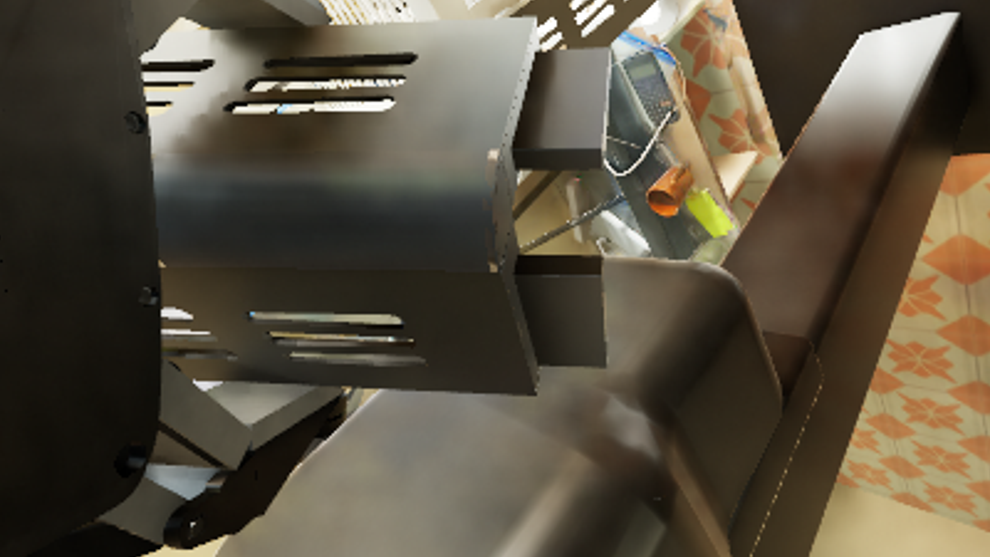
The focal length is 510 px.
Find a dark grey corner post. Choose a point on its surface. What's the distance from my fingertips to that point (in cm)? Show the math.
Where the fingertips would meet: pixel (325, 210), depth ≈ 16.2 cm
Dark grey corner post: pixel (236, 253), depth ≈ 9.5 cm
Forward = object depth − fingertip depth = 9.5 − 16.2 = -6.7 cm
Right of the fingertips ≈ 1.5 cm
Down from the fingertips ≈ 1.5 cm
Distance = √(forward² + right² + down²) = √((-6.7)² + 1.5² + 1.5²) = 7.0 cm
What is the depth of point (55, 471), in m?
0.061
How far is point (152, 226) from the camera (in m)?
0.073
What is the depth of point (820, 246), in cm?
56.4
